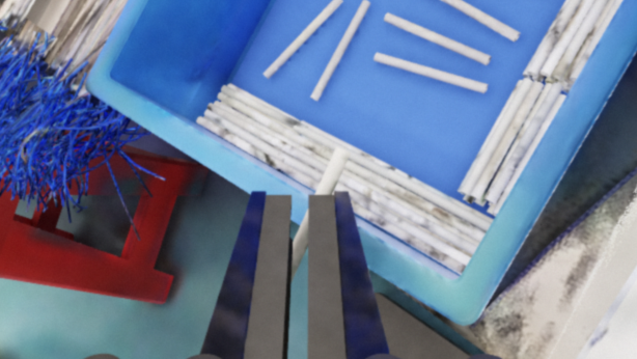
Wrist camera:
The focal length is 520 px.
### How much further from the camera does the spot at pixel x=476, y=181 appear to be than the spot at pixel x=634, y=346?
The spot at pixel x=476, y=181 is 39mm farther back.

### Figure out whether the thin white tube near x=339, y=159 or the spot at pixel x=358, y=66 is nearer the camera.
The closer one is the thin white tube near x=339, y=159.

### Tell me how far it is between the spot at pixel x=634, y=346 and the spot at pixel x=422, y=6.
About 191mm, straight-line.

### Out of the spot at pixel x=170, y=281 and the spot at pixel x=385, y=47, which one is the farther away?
The farther one is the spot at pixel x=170, y=281.

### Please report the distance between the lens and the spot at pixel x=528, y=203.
Roughly 170mm from the viewpoint.

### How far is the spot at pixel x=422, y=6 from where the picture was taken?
About 286mm from the camera.

